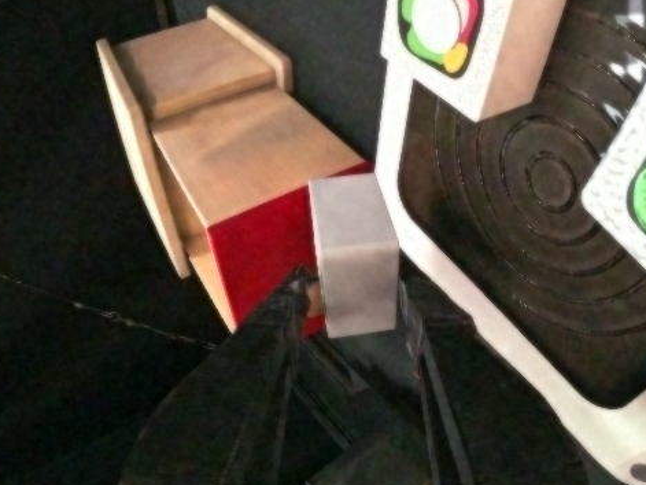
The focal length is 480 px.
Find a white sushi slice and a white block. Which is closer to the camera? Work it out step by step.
White sushi slice: at (467, 35), depth ≈ 9.5 cm
White block: at (372, 293), depth ≈ 13.2 cm
Depths: 9.5 < 13.2
Closer to the camera: white sushi slice
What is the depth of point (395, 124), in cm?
16.6
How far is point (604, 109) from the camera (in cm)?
9.6
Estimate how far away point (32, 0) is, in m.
0.403
